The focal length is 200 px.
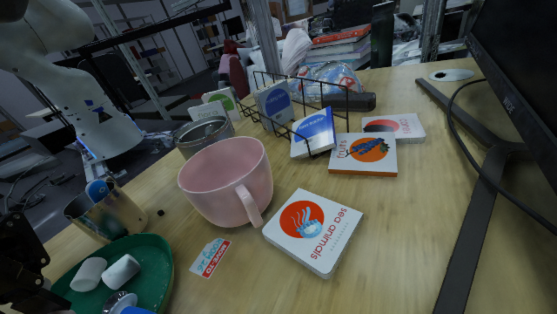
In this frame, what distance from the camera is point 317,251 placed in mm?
225

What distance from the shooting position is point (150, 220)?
0.36 meters

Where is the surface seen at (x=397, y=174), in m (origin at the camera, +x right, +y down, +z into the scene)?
(0.172, 0.025, 0.293)

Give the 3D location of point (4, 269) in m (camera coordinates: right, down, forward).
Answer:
(-0.216, 0.088, 0.160)

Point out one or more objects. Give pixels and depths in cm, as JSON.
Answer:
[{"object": "large pink container", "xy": [216, 175], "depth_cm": 35.4}, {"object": "utensil", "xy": [97, 189], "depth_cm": 27.7}, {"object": "white book", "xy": [320, 230], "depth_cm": 24.4}, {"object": "white marshmallow", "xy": [116, 278], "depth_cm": 24.6}, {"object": "small steel jug", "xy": [117, 221], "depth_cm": 30.3}]

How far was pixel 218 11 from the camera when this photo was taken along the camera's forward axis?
81.8cm

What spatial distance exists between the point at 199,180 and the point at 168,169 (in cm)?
21.3

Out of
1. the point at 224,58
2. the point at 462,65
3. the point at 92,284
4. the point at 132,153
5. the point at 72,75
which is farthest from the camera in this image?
the point at 224,58

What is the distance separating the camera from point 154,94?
1.59m

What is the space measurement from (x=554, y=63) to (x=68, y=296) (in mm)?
618

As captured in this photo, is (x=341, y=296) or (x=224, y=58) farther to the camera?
(x=224, y=58)

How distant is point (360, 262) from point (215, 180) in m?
0.25

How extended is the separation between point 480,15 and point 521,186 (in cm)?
42.2

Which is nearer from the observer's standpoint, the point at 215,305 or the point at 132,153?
the point at 215,305

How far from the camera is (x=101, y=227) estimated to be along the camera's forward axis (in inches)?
11.35

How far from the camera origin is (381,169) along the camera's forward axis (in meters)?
0.30

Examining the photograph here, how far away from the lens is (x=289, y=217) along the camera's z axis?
27.1 centimetres

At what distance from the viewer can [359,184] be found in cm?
30.5
